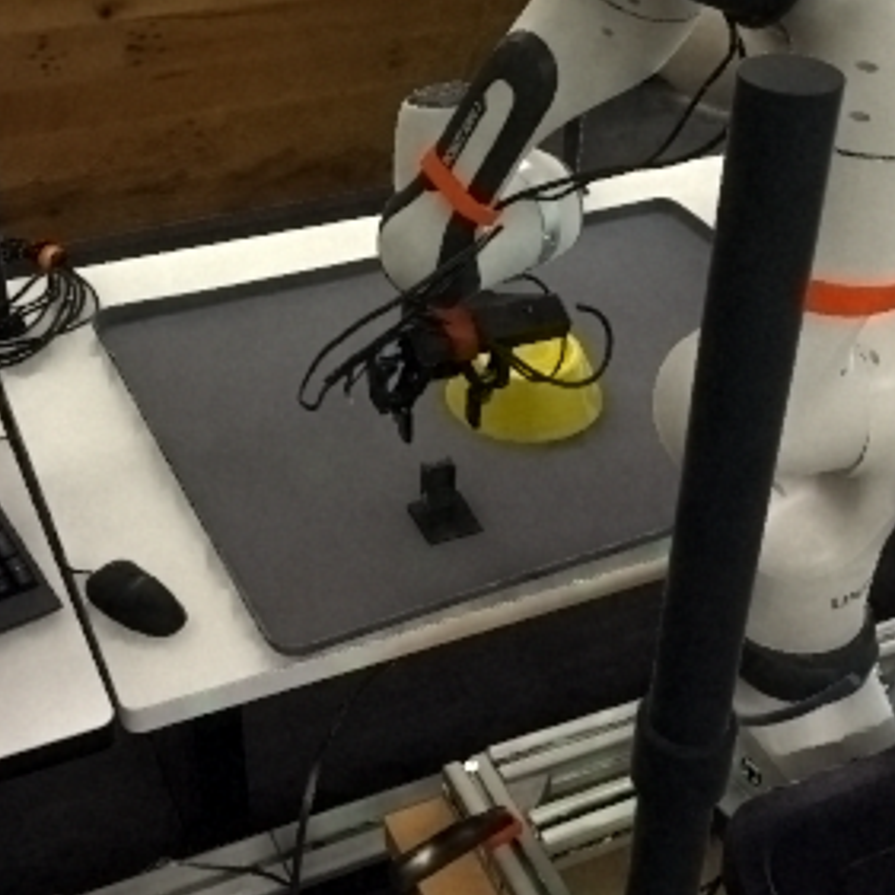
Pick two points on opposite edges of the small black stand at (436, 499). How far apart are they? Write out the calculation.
Physical size ≈ 8.1 cm
Edge pixels: (420, 462), (453, 537)
Apparent size = √((453 - 420)² + (537 - 462)²) = 82 px
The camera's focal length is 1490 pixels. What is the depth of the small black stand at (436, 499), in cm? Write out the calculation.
Depth = focal length · physical size / apparent size = 1490 · 8.1 / 82 = 147.2 cm
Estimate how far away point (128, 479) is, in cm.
152.9
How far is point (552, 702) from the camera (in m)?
2.316
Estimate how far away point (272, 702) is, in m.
2.285
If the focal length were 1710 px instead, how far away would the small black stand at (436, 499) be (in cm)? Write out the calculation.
Depth = focal length · physical size / apparent size = 1710 · 8.1 / 82 = 168.9 cm
